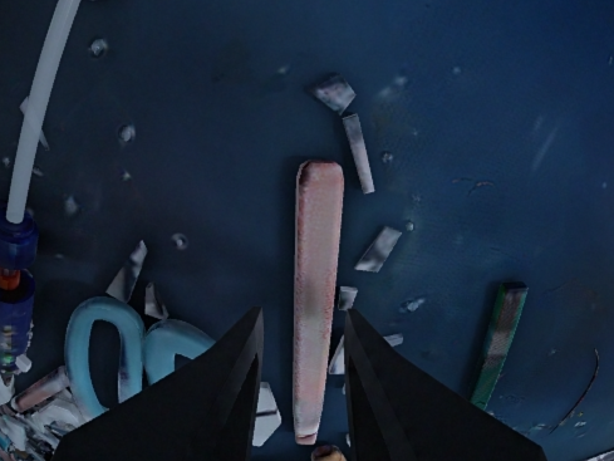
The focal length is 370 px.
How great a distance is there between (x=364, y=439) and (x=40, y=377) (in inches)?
7.42

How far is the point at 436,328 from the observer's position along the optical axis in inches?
5.45

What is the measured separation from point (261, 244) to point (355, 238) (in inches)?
1.26

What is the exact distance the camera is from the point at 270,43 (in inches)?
3.91

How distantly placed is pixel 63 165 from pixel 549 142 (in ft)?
0.58

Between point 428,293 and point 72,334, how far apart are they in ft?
0.48

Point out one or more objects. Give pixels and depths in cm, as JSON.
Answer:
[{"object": "pink stick", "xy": [307, 398], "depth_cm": 14.4}, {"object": "light blue scissors", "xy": [138, 348], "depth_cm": 13.4}]

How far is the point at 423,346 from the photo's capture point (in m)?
0.14

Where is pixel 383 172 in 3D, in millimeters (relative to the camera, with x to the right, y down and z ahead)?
(25, -18, 114)

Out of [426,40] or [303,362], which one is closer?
[426,40]

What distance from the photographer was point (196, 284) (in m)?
0.13

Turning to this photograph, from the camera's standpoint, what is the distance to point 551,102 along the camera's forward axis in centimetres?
10.3

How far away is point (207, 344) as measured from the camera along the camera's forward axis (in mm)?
133

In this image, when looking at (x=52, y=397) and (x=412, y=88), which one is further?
(x=52, y=397)

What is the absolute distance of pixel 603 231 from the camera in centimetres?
12.2

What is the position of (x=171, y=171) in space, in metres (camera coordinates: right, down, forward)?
(-0.045, -0.019, 0.115)

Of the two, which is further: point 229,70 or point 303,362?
point 303,362

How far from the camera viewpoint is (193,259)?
12.8cm
